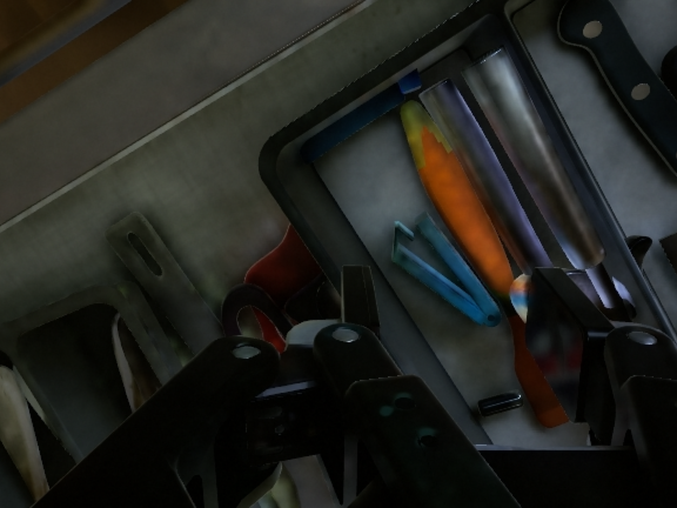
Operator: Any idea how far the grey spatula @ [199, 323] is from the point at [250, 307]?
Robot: Approximately 27 mm
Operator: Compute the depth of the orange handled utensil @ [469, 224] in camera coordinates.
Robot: Approximately 304 mm
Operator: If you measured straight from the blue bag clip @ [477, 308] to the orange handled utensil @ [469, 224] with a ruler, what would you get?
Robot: Approximately 41 mm
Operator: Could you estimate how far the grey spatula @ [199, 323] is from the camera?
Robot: Approximately 337 mm
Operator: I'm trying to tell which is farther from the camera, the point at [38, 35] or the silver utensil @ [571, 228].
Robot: The silver utensil @ [571, 228]
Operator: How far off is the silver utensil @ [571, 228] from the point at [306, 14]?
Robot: Approximately 171 mm
